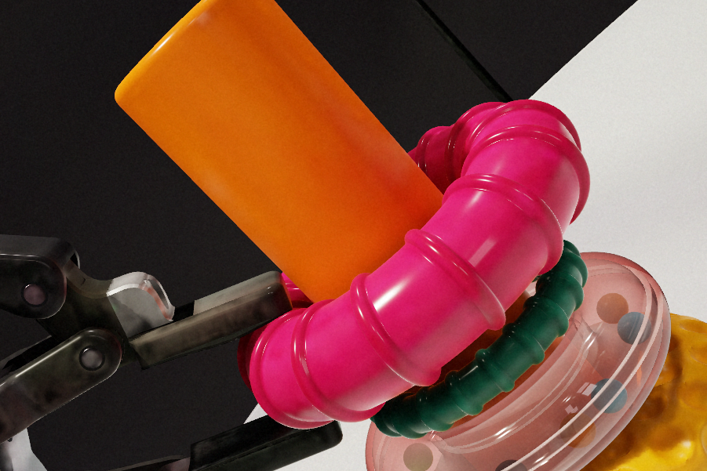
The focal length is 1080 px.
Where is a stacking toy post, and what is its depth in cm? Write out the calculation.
Pixel: (264, 111)
Opposite edges: (215, 203), (346, 82)
Apparent size = sqrt((346 - 215)**2 + (203 - 82)**2) = 178 px
True size ~ 3.9 cm
Depth = focal length * true size / apparent size = 1080 * 3.9 / 178 = 23.7 cm
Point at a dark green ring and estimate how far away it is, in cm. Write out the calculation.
Pixel: (486, 375)
Opposite edges: (404, 436), (587, 269)
Apparent size = sqrt((587 - 404)**2 + (436 - 269)**2) = 248 px
True size ~ 5.6 cm
Depth = focal length * true size / apparent size = 1080 * 5.6 / 248 = 24.4 cm
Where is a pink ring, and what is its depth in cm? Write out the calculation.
Pixel: (358, 344)
Opposite edges: (271, 418), (572, 123)
Apparent size = sqrt((572 - 271)**2 + (418 - 123)**2) = 421 px
True size ~ 9.1 cm
Depth = focal length * true size / apparent size = 1080 * 9.1 / 421 = 23.3 cm
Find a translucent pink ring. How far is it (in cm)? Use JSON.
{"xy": [543, 416], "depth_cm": 22.4}
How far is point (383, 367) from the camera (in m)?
0.214
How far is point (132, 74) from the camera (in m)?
0.223
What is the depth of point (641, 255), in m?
0.469
